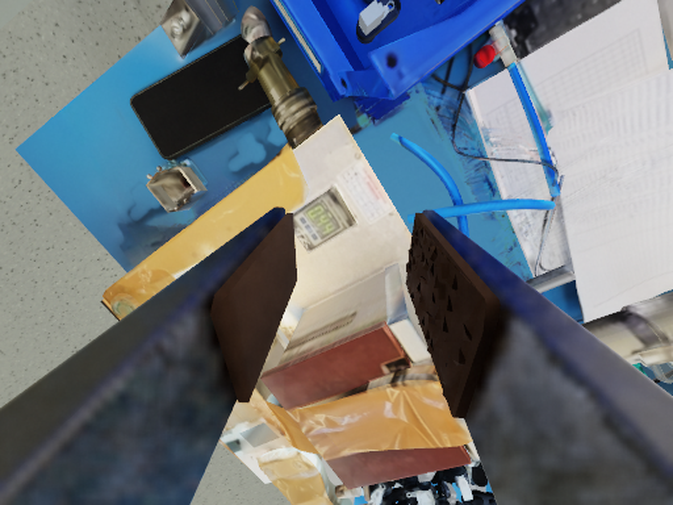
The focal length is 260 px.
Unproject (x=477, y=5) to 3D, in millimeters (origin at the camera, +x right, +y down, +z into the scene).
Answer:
(77, -135, 142)

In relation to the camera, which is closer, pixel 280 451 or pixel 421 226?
pixel 421 226

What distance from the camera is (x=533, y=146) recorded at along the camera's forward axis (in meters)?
0.334

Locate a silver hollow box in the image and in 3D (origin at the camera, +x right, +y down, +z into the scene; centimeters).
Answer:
(175, 187), at (-21.2, -8.6, 34.2)

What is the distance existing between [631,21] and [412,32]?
25.9 centimetres

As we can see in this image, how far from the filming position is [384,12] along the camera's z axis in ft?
0.887

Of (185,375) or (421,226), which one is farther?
(421,226)

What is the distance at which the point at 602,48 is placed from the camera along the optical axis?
309 mm

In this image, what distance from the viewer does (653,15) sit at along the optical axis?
0.991 feet

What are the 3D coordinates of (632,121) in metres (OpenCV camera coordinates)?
(0.361, -0.159, 0.316)

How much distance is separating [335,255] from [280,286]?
0.136 meters

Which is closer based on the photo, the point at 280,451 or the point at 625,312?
the point at 625,312

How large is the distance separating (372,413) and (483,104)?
0.364 metres

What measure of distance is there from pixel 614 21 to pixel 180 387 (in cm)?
52.3

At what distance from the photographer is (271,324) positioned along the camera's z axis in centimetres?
6.2

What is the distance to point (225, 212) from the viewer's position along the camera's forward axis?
0.205 m

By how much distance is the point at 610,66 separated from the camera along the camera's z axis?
31.4cm

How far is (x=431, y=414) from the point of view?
0.434 ft
